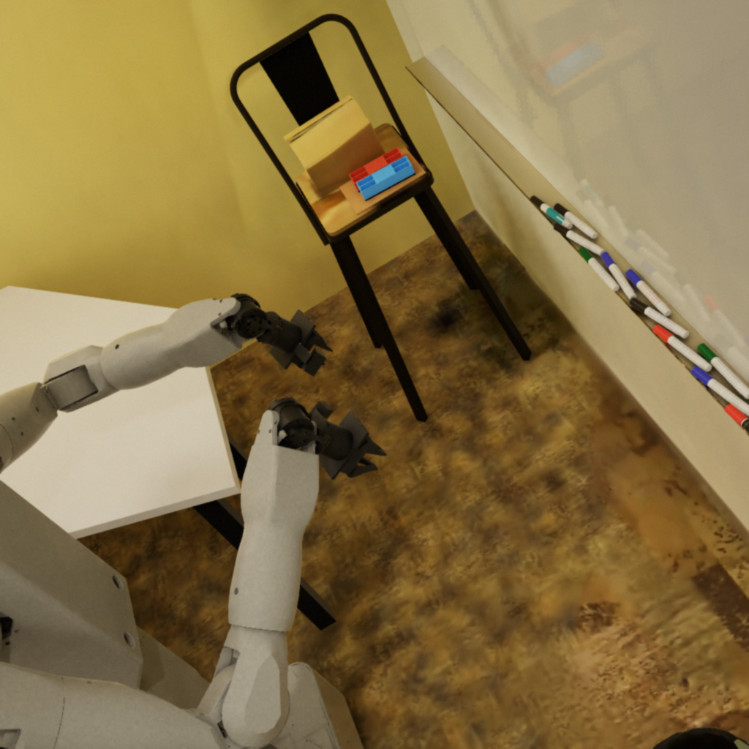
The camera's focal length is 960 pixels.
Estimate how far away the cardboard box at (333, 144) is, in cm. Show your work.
Real size ≈ 20.5 cm
Opposite edges: (302, 165), (369, 121)
Size in pixels = √((369 − 302)² + (165 − 121)²) = 80 px
Distance from the camera = focal length × real size ÷ size in pixels = 960 × 20.5 ÷ 80 = 246.0 cm
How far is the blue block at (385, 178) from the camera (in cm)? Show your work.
Real size ≈ 14.4 cm
Opposite edges: (360, 192), (411, 164)
Size in pixels = √((411 − 360)² + (192 − 164)²) = 58 px
Distance from the camera = focal length × real size ÷ size in pixels = 960 × 14.4 ÷ 58 = 238.3 cm
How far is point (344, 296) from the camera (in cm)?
340.8
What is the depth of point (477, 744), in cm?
225.3
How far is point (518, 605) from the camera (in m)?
2.428
